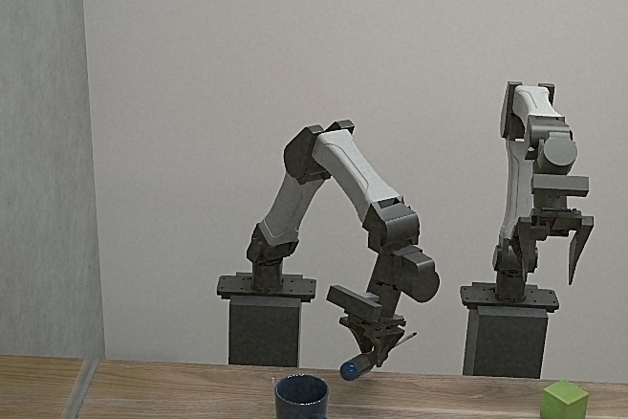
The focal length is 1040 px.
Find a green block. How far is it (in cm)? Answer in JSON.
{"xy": [565, 408], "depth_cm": 172.3}
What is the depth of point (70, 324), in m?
2.469
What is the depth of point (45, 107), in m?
2.213
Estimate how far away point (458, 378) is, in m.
1.868
